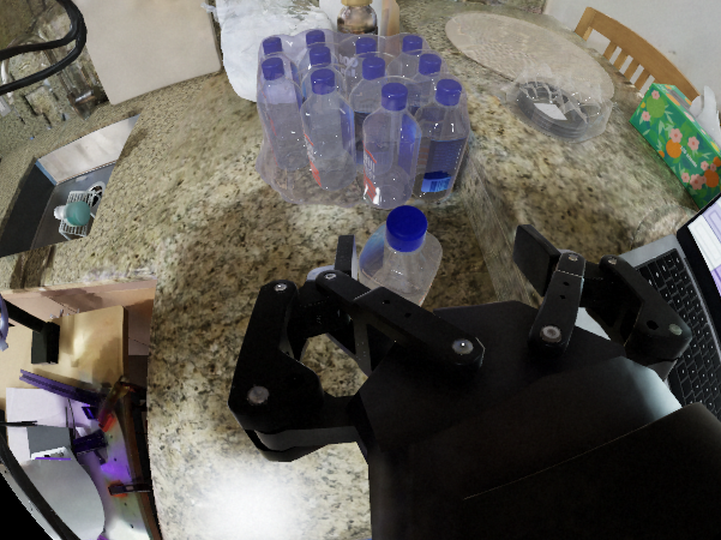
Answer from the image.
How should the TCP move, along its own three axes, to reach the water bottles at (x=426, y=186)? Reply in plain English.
Go 4.3 centimeters right, 3.7 centimeters down and 24.1 centimeters forward.
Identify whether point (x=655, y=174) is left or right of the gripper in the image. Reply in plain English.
The answer is right.
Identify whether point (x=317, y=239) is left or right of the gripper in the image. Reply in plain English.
The answer is left.
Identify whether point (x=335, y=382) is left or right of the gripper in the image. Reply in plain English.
The answer is left.
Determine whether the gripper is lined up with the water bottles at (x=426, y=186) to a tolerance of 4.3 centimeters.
No.
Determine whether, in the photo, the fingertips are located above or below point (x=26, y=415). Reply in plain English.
The fingertips appear above point (x=26, y=415) in the photo.
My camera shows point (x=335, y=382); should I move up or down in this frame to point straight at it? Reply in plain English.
It's down.
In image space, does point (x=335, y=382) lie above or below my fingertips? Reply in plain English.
In the shot, point (x=335, y=382) is below the fingertips.
